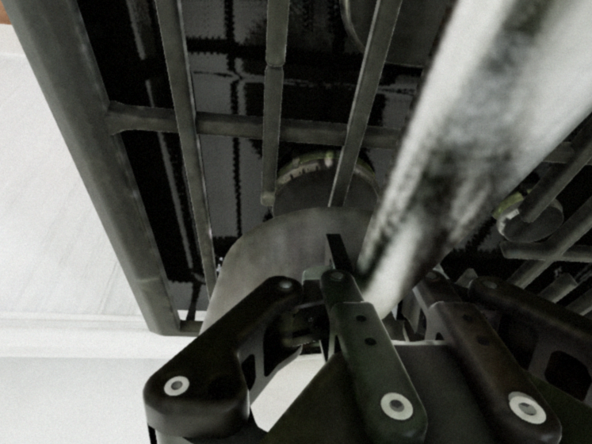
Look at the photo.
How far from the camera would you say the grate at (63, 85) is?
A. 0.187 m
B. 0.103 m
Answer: A.
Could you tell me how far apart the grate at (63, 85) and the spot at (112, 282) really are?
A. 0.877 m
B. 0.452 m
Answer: B.
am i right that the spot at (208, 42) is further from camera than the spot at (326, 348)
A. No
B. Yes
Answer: B.
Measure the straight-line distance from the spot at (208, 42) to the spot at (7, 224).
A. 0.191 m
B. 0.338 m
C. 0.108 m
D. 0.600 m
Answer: D.
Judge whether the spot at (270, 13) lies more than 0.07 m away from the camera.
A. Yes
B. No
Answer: A.
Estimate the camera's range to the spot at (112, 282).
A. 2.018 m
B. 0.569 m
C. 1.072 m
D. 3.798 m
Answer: B.
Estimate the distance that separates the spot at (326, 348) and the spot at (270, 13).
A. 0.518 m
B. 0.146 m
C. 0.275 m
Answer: B.
